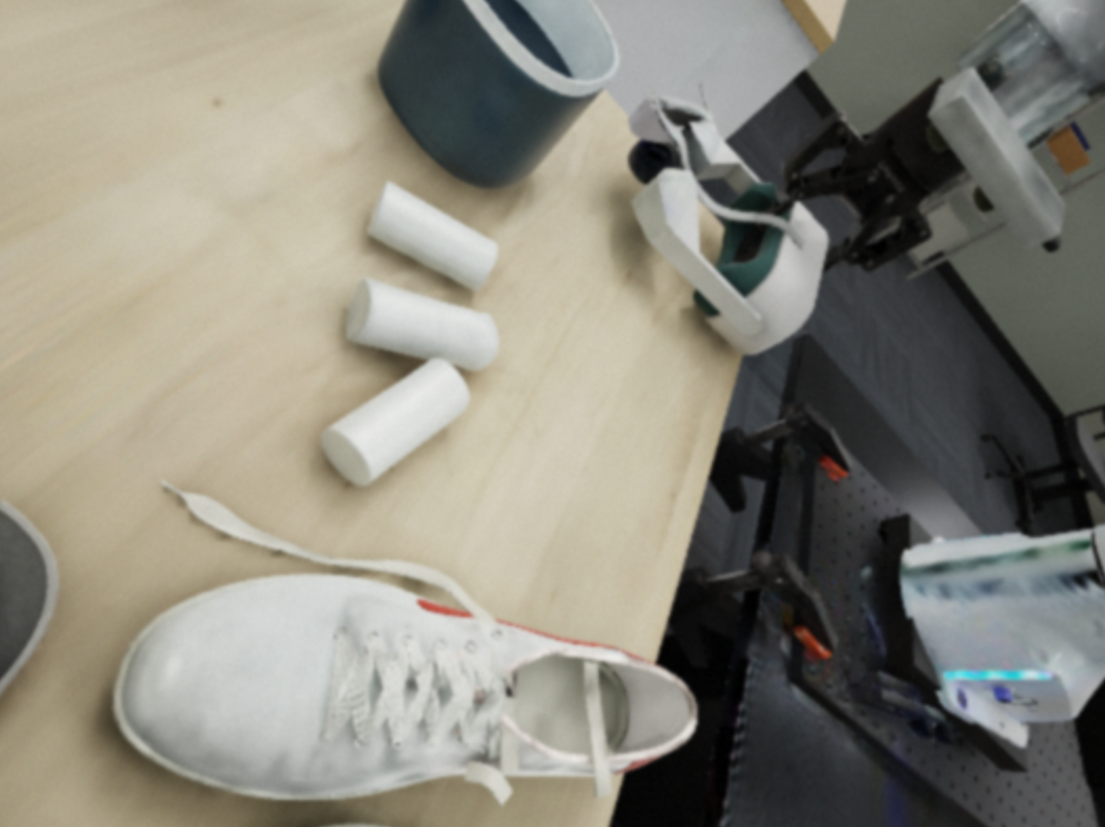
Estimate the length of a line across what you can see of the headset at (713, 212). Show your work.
True size ≈ 23.2 cm
Opposite edges: (631, 115), (804, 321)
Size in the image = √((804 - 631)² + (321 - 115)²) = 269 px
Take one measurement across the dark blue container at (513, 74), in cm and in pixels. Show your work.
True size ≈ 15.1 cm
Opposite edges: (382, 92), (598, 92)
Size in the image = 598 - 382 = 216 px
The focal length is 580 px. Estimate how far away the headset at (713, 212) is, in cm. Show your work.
Distance from the camera = focal length · true size / size in the image = 580 · 23.2 / 269 = 50.0 cm
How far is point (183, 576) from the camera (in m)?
0.24
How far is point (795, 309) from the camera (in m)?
0.51
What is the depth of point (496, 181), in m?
0.43
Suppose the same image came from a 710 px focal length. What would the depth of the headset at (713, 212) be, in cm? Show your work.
Distance from the camera = focal length · true size / size in the image = 710 · 23.2 / 269 = 61.2 cm
